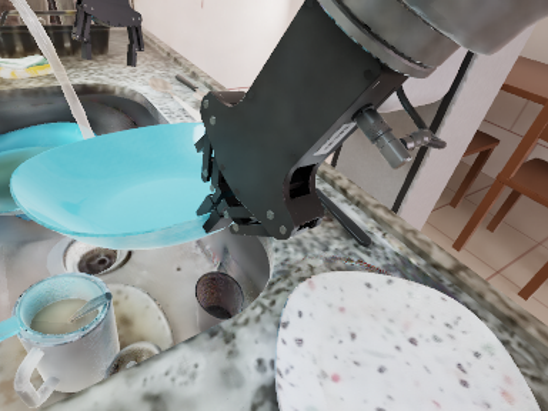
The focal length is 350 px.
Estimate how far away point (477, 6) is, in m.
0.029
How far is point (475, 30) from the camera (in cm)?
3.1
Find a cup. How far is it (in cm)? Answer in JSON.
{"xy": [34, 316], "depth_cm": 34.3}
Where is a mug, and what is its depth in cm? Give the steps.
Location: (72, 360)
Opposite edges: (15, 372), (118, 338)
Size in the image = √((118 − 15)² + (372 − 338)²) = 108 px
Real size ≈ 9.8 cm
Depth = focal length × real size / size in the image = 350 × 9.8 / 108 = 31.8 cm
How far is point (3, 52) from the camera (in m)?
0.665
